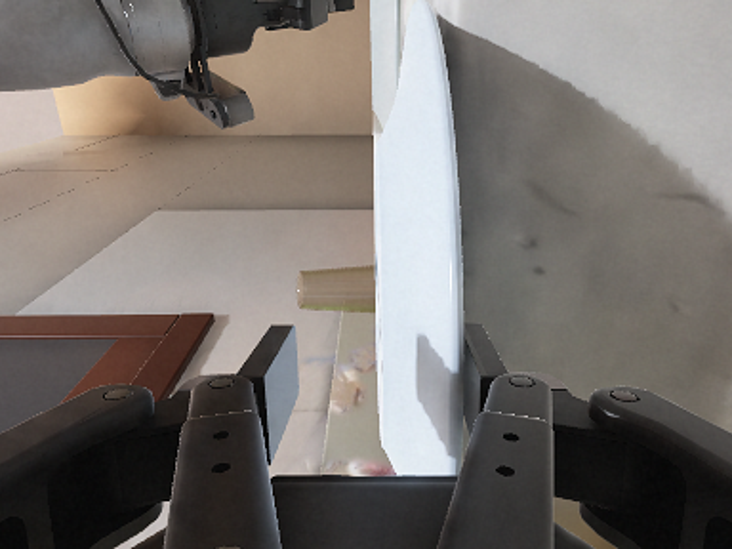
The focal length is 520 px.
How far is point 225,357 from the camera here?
668mm

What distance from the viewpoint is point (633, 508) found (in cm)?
9.4

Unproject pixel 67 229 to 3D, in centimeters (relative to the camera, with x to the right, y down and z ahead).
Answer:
(-65.1, -9.8, 115.8)

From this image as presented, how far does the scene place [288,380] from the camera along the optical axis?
138 millimetres

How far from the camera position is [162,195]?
1414 mm

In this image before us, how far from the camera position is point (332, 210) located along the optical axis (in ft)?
4.12

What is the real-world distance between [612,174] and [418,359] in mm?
83

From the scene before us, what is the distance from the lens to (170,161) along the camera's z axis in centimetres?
183.7

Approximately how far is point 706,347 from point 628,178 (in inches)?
2.42

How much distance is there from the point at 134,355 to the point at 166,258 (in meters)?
0.36

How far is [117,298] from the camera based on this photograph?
2.730ft

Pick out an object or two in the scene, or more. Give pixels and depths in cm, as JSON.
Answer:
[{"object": "drinking glass", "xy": [340, 296], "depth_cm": 65.6}]

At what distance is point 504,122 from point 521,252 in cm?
4.5

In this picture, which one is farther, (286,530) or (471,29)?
(471,29)

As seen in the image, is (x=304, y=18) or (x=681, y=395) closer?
(x=681, y=395)

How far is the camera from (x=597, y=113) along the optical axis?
153 millimetres

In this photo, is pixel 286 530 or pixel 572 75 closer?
pixel 286 530

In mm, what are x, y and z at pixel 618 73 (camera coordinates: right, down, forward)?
(73, -58, 147)
